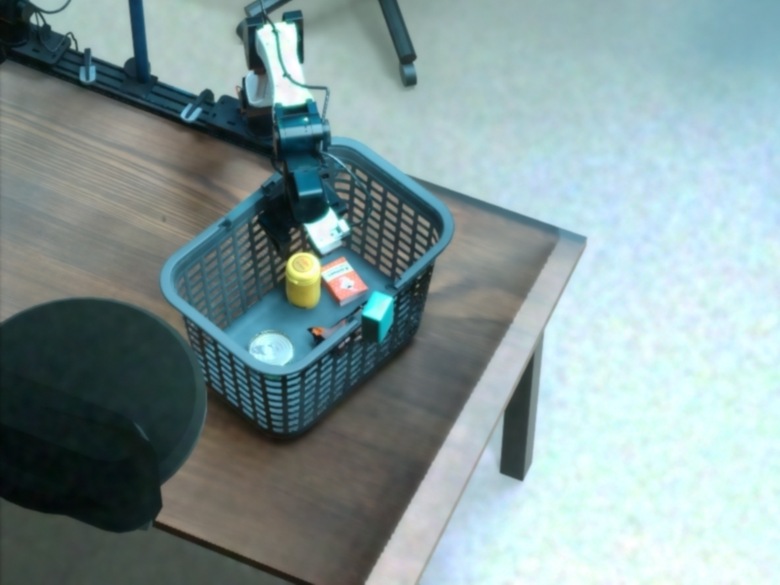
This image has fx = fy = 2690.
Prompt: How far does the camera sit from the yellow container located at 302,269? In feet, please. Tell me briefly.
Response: 14.5 feet.

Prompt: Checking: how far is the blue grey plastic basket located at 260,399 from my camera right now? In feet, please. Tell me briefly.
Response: 13.9 feet or so.

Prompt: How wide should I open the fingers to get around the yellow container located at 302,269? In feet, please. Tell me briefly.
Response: About 0.2 feet, judging by the image.

